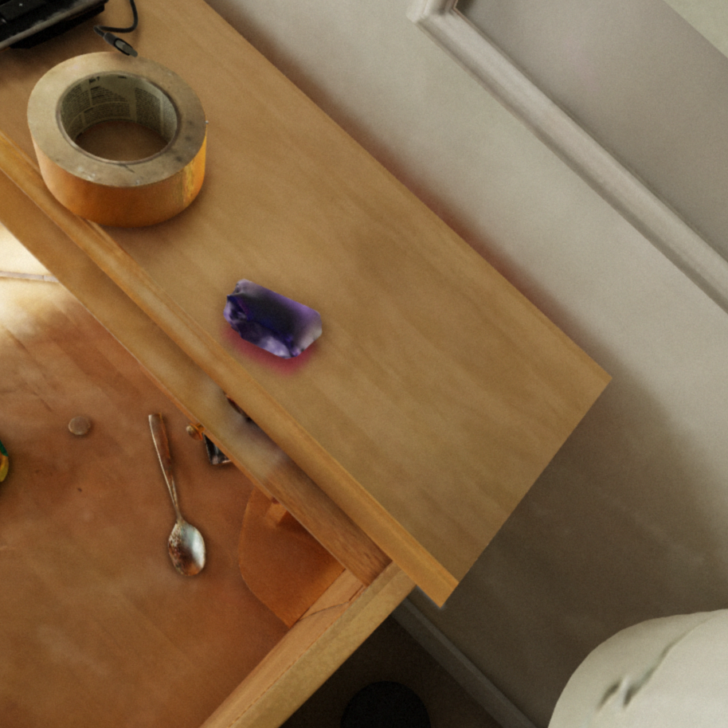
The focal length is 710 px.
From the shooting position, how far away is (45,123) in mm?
486

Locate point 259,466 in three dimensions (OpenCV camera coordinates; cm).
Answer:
(-7.8, 7.7, 52.6)

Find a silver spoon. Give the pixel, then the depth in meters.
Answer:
(187, 540), 0.843 meters

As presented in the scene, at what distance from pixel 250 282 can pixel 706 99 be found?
1.000 ft

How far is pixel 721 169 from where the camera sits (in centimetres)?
42.5

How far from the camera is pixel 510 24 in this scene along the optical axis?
0.47 m

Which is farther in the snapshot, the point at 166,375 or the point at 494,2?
the point at 166,375

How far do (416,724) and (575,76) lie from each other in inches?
54.88

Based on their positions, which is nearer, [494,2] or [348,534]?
[494,2]

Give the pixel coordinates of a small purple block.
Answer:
(251, 300)

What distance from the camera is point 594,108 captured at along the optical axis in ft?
1.51

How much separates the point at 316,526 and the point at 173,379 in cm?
15.5

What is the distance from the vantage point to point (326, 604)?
66.2 cm

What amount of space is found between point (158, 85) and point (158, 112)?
2.5 centimetres

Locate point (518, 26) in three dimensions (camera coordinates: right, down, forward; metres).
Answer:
(0.100, -0.217, 0.464)

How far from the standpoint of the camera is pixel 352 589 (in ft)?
1.88

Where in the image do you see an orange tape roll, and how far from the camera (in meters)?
[116, 189], 0.482 meters

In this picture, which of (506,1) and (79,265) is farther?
(79,265)

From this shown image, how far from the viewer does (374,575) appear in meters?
0.51

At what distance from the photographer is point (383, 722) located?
1.46 meters
